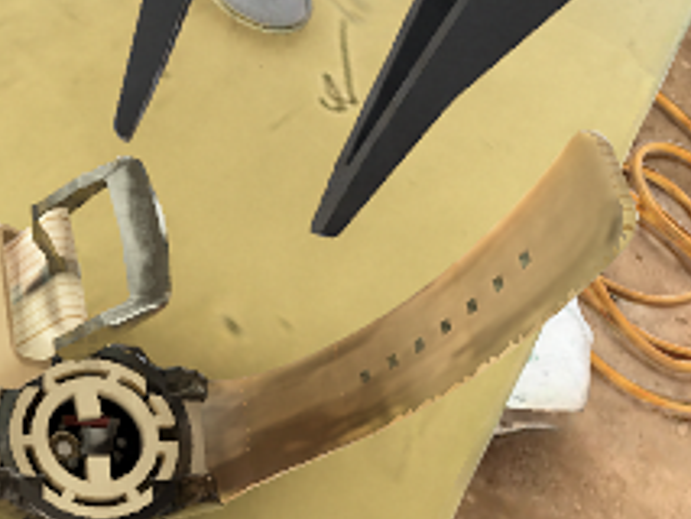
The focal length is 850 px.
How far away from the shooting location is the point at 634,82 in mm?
363

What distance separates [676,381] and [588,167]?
135.7cm

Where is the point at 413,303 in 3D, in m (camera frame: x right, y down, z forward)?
(0.011, 0.009, 0.160)

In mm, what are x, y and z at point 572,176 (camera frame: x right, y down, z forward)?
(31, -11, 131)

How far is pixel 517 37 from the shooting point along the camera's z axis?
0.516 ft

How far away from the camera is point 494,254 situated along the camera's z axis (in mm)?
146

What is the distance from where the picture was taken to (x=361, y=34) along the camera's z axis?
0.30m

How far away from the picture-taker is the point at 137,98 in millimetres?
156

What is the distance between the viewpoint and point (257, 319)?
0.21 m

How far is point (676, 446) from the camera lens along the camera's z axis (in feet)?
4.30

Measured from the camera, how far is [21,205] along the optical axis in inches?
7.87

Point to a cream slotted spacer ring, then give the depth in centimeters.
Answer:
[21,442], 15.7 centimeters

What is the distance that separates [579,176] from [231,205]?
12.1cm
